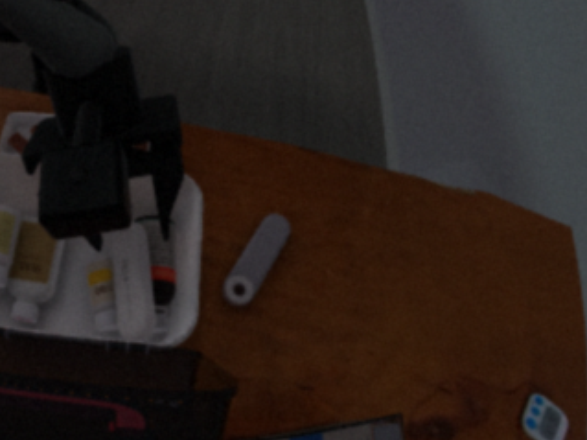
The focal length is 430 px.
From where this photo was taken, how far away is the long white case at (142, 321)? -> ~346 millimetres
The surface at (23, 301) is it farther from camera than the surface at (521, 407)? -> No
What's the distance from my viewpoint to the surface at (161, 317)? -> ~382 millimetres
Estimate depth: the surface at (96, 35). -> ~206 millimetres
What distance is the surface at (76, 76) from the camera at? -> ~211 millimetres
